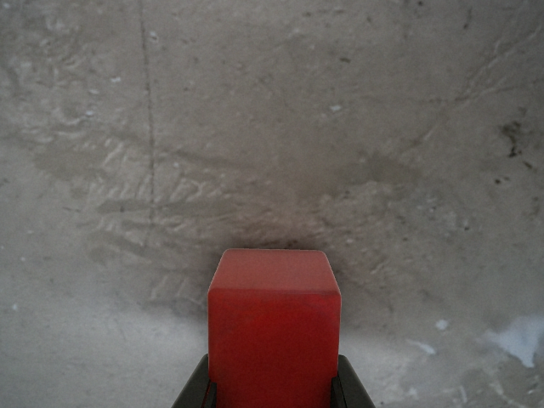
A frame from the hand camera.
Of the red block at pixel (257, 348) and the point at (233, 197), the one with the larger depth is the point at (233, 197).
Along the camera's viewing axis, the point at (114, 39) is 95 mm out.
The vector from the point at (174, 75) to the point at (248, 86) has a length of 20 mm.
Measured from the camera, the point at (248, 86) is 97 mm away.
